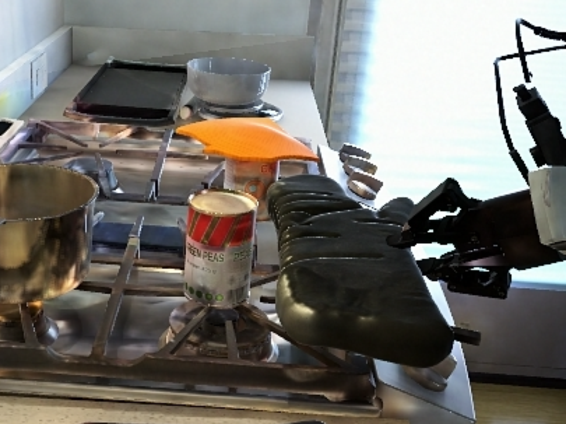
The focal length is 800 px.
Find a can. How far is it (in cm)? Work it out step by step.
Position in the image: (210, 220)
Endpoints: (217, 309), (223, 189)
Span in pixels = sqrt((223 - 217)**2 + (309 - 189)**2) = 120 px
Real span ~ 13.1 cm
Depth = focal length * real span / span in pixels = 800 * 13.1 / 120 = 87.3 cm
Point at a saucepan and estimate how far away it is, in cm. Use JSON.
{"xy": [59, 199], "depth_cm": 94.0}
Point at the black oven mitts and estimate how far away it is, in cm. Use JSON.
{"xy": [351, 267], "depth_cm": 77.5}
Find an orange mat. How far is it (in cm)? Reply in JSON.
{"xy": [262, 136], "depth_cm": 104.2}
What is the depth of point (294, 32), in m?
2.061
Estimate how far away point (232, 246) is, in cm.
82.4
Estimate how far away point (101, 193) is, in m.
1.205
